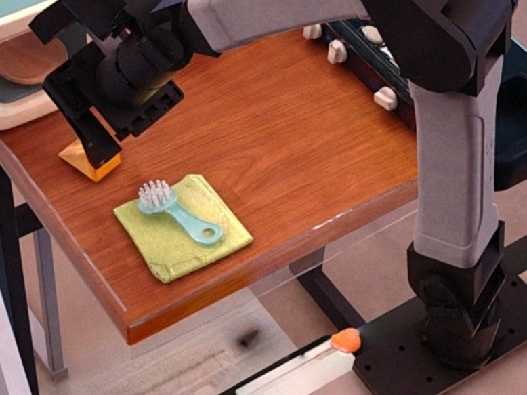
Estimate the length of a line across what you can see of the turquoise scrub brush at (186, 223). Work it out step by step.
True span ≈ 8.7 cm
Edge pixels: (145, 190), (211, 243)
Apparent span = √((211 − 145)² + (243 − 190)²) = 85 px
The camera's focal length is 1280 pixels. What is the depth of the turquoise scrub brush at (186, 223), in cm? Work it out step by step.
Distance from the camera = focal length × true span ÷ apparent span = 1280 × 8.7 ÷ 85 = 131.0 cm
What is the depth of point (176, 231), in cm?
130.1
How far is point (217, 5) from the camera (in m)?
1.050
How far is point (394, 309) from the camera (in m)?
1.255
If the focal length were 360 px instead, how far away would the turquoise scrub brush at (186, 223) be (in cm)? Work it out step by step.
Distance from the camera = focal length × true span ÷ apparent span = 360 × 8.7 ÷ 85 = 36.8 cm
